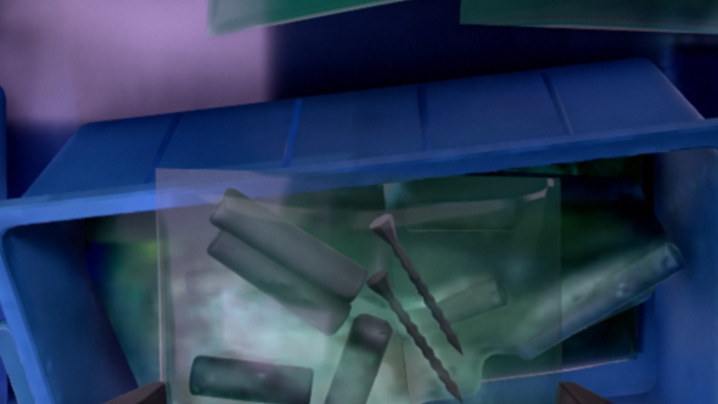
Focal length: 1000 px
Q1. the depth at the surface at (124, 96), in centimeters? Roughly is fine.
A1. 23 cm

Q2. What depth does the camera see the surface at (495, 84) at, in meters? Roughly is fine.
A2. 0.21 m

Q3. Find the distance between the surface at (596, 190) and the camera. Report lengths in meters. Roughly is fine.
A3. 0.21 m

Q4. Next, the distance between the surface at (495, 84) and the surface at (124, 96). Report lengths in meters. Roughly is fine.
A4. 0.08 m

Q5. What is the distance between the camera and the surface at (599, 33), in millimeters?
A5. 216 mm

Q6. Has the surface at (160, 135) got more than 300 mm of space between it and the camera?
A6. No

